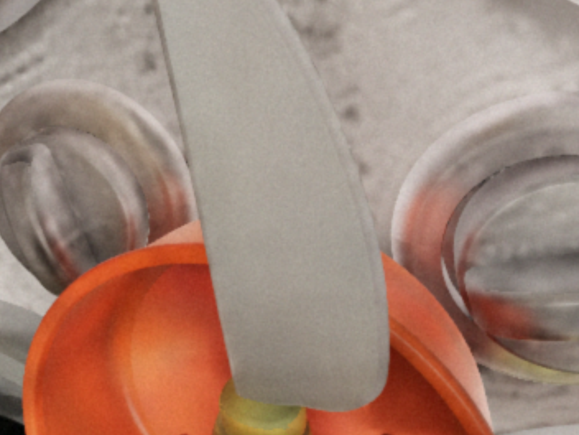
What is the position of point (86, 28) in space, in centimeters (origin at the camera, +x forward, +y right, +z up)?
(11.0, -4.2, 3.9)

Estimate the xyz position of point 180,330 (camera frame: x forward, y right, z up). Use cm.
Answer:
(12.5, -2.4, -2.4)

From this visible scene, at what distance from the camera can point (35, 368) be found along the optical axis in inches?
4.15

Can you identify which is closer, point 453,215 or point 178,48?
point 178,48

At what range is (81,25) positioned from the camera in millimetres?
110

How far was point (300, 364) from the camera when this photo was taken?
0.09 meters

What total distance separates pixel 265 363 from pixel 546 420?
6.5cm

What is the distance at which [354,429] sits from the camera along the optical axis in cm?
12.1

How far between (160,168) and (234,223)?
0.04m

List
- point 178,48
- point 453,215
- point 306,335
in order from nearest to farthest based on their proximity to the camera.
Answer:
1. point 178,48
2. point 306,335
3. point 453,215

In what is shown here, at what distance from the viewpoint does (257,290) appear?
83 mm

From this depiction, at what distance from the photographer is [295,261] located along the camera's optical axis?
77 millimetres

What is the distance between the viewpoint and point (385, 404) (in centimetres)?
11.7

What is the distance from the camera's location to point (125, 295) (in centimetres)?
12.4

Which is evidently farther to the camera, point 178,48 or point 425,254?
point 425,254

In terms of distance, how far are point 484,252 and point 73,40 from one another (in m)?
0.09

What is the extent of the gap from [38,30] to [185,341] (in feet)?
0.24
